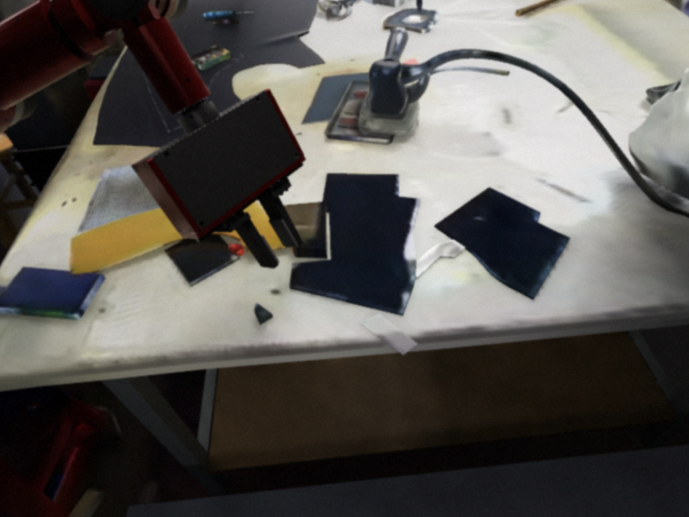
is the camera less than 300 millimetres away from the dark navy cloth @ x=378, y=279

no

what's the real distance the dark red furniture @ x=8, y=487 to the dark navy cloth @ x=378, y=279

1067 millimetres

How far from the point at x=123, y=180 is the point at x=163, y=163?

449 millimetres

